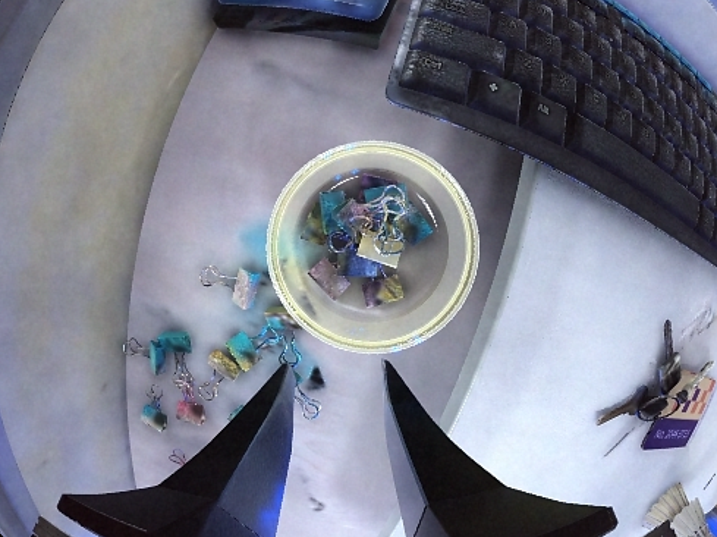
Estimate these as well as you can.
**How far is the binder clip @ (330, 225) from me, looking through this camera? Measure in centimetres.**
It's 17 cm away.

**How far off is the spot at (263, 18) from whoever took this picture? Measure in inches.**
The spot at (263, 18) sits about 6 in away.

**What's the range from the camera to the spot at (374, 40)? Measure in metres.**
I'd say 0.16 m.

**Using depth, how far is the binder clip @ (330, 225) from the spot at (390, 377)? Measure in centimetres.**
10 cm

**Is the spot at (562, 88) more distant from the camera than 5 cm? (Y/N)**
Y.

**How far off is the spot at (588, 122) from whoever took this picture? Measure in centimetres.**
Roughly 10 cm.

